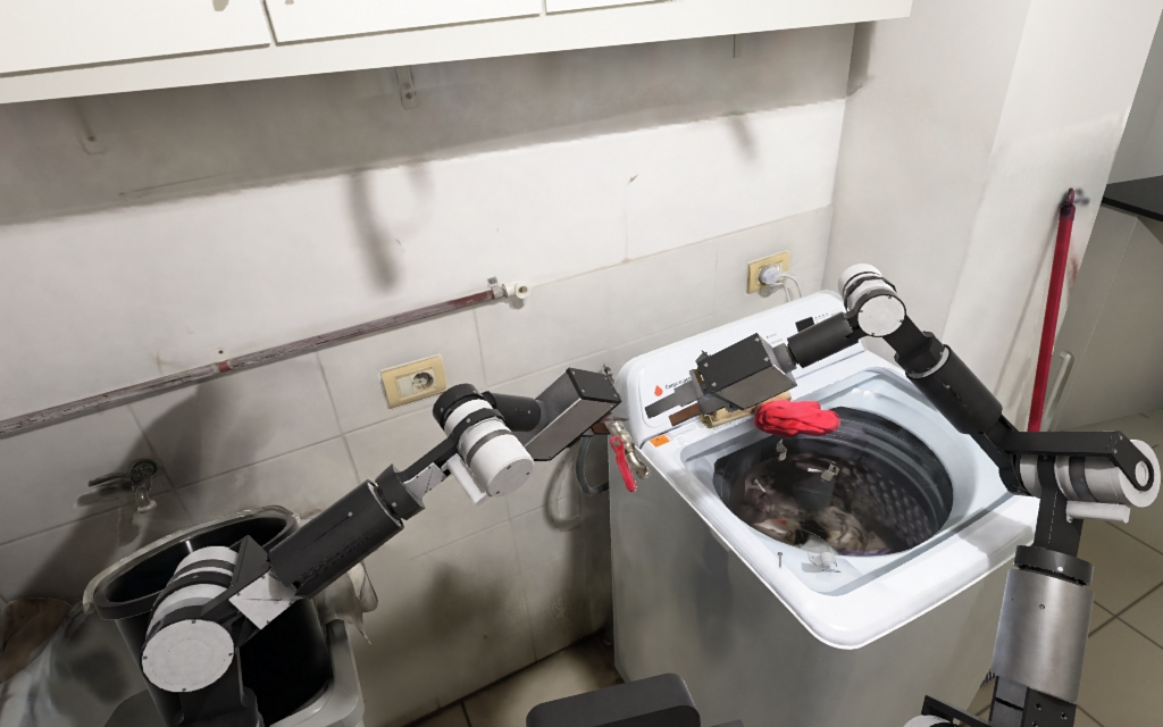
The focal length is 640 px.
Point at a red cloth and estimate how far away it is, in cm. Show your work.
Position in the image: (786, 411)
Edges: (754, 418), (839, 418)
Size in the image = 839 - 754 = 85 px
Physical size: about 16.4 cm
Distance = focal length * physical size / size in the image = 640 * 16.4 / 85 = 123.5 cm
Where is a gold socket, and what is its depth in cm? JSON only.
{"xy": [752, 269], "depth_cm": 154.1}
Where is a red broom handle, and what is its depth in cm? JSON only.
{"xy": [1054, 298], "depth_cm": 143.3}
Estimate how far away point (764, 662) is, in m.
1.04
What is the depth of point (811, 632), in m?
0.90
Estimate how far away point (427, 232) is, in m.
1.16
